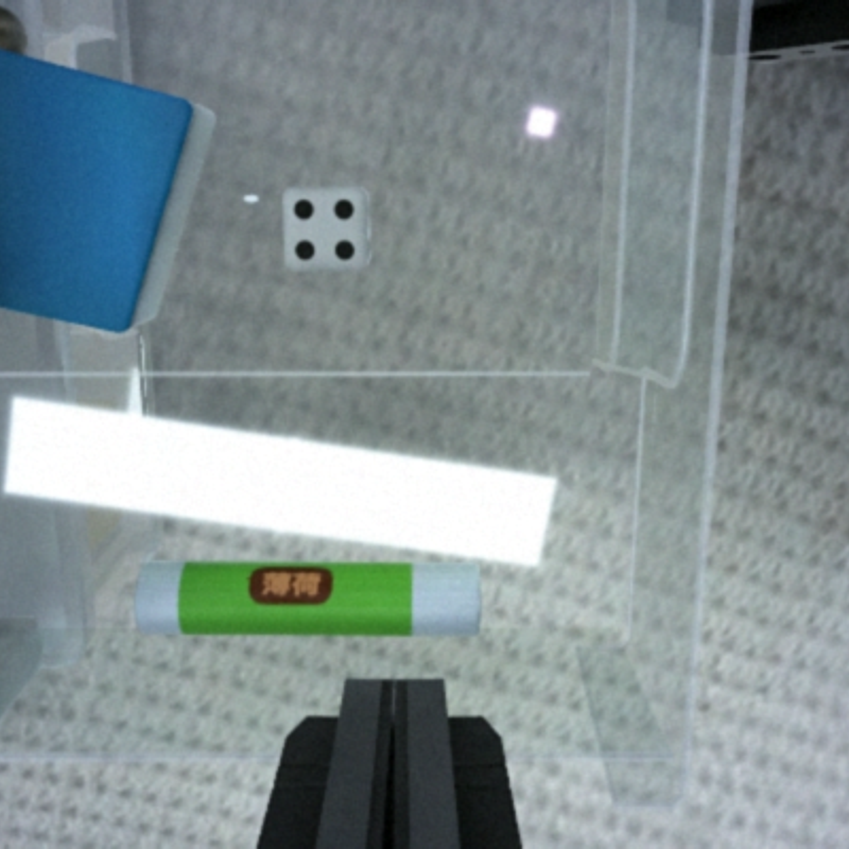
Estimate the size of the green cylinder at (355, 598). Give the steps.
Actual size ≈ 5.0 cm
Endpoints: (238, 597), (481, 600)
Size in the image = sqrt((481 - 238)^2 + (600 - 597)^2) = 243 px
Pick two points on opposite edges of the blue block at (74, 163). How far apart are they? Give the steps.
Actual size ≈ 4.4 cm
Endpoints: (35, 313), (98, 76)
Size in the image = sqrt((98 - 35)^2 + (313 - 76)^2) = 245 px
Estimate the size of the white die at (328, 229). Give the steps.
Actual size ≈ 1.6 cm
Endpoints: (282, 229), (371, 229)
Size in the image = 371 - 282 = 89 px
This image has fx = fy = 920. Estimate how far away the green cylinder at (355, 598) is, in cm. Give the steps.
Distance = focal length * actual size / size in the image = 920 * 5.0 / 243 = 18.9 cm
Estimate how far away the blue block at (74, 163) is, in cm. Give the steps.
Distance = focal length * actual size / size in the image = 920 * 4.4 / 245 = 16.5 cm
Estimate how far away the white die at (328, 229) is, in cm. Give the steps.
Distance = focal length * actual size / size in the image = 920 * 1.6 / 89 = 16.5 cm
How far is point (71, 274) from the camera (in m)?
0.17
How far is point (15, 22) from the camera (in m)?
0.17
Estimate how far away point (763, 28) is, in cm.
15.3
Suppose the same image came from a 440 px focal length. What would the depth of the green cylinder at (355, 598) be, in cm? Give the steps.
Distance = focal length * actual size / size in the image = 440 * 5.0 / 243 = 9.1 cm
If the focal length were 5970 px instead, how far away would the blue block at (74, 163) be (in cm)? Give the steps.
Distance = focal length * actual size / size in the image = 5970 * 4.4 / 245 = 107.2 cm
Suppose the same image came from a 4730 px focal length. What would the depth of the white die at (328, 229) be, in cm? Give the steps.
Distance = focal length * actual size / size in the image = 4730 * 1.6 / 89 = 85.0 cm
